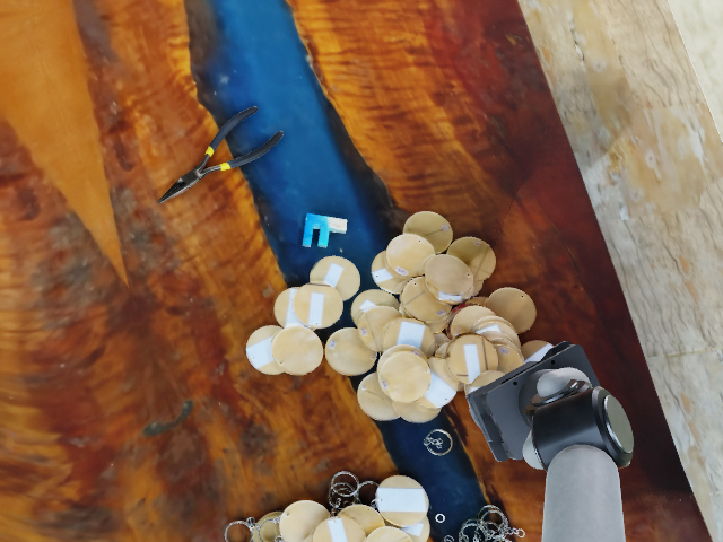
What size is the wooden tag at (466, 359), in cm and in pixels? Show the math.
True size ≈ 5.0 cm
Edge pixels: (449, 369), (492, 345)
Size in the image = √((492 − 449)² + (369 − 345)²) = 49 px
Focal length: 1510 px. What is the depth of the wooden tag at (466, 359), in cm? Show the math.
Distance = focal length × true size ÷ size in the image = 1510 × 5.0 ÷ 49 = 154.1 cm
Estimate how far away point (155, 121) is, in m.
1.580
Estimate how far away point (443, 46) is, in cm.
165.9
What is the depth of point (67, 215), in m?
1.519
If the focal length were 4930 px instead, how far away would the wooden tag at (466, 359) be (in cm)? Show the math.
Distance = focal length × true size ÷ size in the image = 4930 × 5.0 ÷ 49 = 503.1 cm
